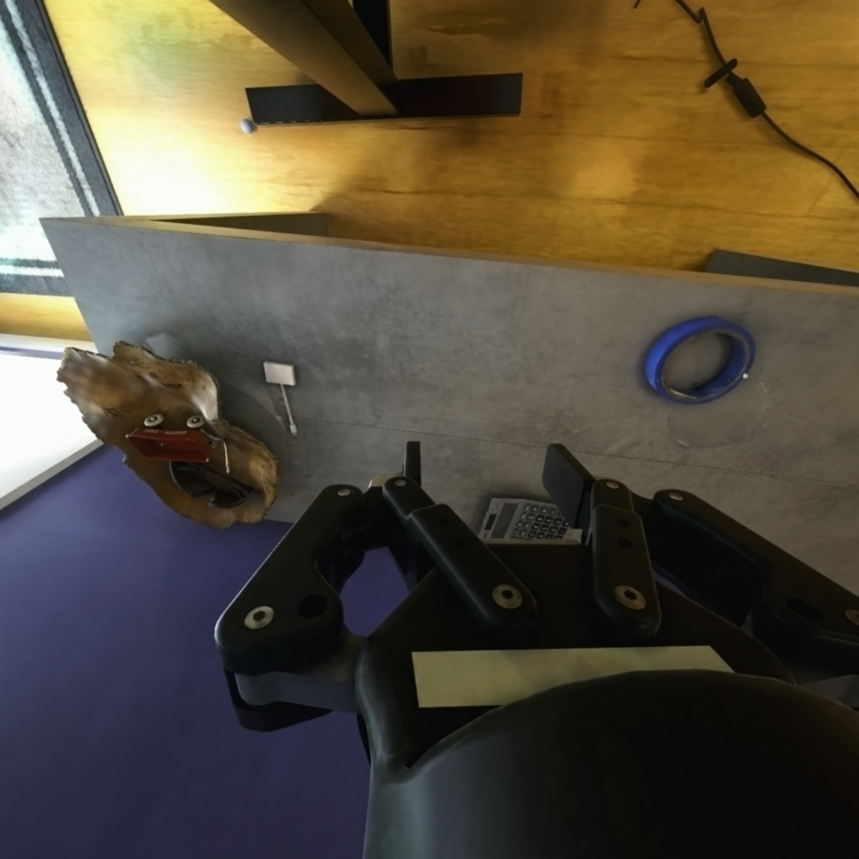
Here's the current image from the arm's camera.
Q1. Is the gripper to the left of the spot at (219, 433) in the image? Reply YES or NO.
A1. NO

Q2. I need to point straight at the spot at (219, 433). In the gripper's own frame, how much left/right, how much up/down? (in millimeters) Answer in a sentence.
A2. Move the gripper 311 mm to the left and 110 mm down.

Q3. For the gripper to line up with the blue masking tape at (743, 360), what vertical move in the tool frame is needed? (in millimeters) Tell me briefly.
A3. I'd say 7 mm up.

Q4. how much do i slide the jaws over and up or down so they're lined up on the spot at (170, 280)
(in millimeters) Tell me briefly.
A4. 322 mm to the left and 86 mm up.

